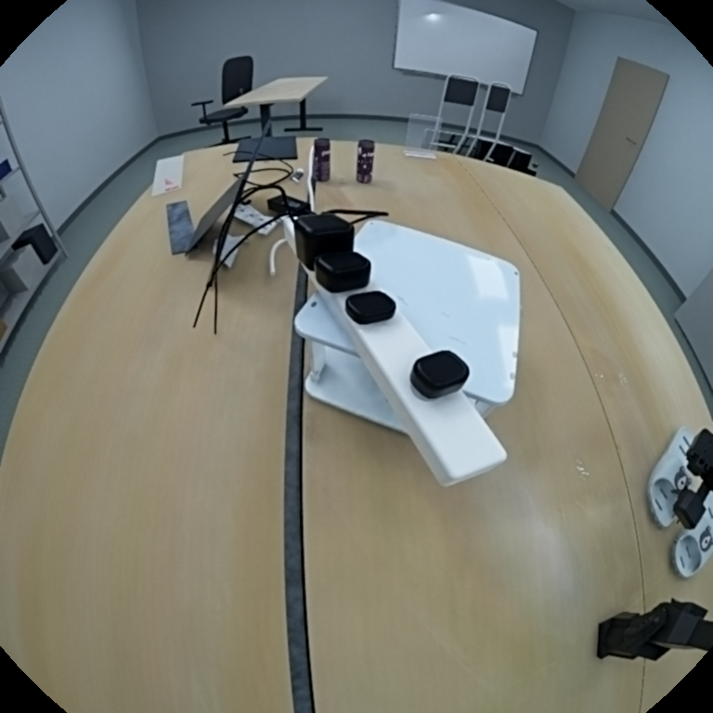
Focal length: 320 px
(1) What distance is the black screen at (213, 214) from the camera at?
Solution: 60.5 cm
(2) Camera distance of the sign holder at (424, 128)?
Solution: 94.6 cm
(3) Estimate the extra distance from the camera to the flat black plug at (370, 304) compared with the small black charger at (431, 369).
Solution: 4.9 cm
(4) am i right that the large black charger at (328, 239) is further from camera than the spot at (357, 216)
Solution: no
